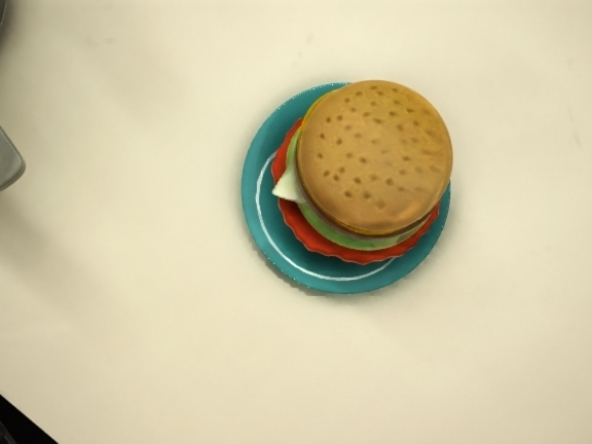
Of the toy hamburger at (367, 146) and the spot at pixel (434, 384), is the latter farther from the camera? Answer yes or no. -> yes
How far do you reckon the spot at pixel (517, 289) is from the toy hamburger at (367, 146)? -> 121mm
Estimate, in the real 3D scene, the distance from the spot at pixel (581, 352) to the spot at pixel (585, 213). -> 68mm
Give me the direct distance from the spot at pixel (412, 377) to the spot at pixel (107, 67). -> 216mm
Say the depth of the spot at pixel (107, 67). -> 435mm
